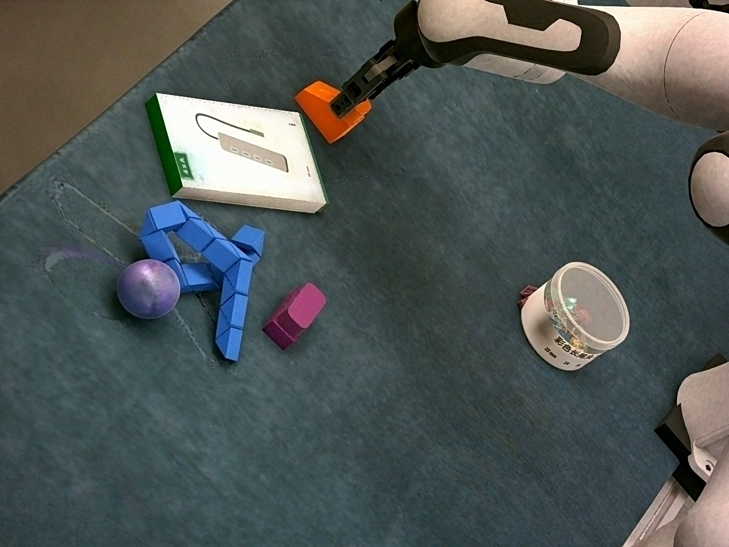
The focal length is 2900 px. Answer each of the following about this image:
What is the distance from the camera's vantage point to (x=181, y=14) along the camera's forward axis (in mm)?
4276

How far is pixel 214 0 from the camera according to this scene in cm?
434.0

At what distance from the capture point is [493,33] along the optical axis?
9.146 ft

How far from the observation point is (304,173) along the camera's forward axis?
305.5 cm

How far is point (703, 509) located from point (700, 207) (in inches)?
10.82

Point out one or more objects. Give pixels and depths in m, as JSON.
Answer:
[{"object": "magenta block", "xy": [291, 320], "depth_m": 2.906}, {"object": "clear plastic jar", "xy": [566, 348], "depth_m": 3.160}, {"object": "blue snake puzzle", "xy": [167, 216], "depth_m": 2.838}]

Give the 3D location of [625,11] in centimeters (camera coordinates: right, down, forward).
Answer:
(24.5, -24.6, 272.0)

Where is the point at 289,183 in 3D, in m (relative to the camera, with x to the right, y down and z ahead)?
(-0.079, -0.094, 3.032)

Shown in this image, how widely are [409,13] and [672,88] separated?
42.0cm

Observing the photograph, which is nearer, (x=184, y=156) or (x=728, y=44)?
(x=728, y=44)

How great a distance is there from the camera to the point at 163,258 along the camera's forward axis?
2.847 meters

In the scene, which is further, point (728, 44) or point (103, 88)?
point (103, 88)

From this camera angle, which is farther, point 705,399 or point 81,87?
point 81,87

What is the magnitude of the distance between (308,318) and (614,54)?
1.439 ft

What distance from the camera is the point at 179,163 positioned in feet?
9.653

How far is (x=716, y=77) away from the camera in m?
2.632

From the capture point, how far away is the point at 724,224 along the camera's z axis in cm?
257.0

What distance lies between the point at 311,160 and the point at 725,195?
2.104 ft
